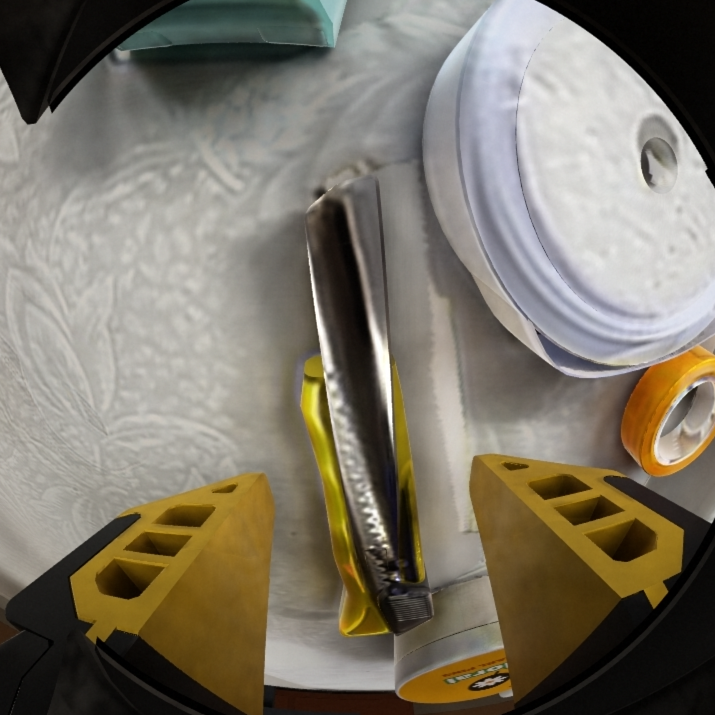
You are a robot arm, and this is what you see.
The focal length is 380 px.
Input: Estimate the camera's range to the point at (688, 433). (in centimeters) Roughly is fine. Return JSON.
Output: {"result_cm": 10}
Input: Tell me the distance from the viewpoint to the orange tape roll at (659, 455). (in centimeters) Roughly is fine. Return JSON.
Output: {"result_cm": 10}
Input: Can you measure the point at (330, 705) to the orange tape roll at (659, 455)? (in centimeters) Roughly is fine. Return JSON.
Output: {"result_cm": 168}
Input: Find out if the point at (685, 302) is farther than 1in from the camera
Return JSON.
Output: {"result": true}
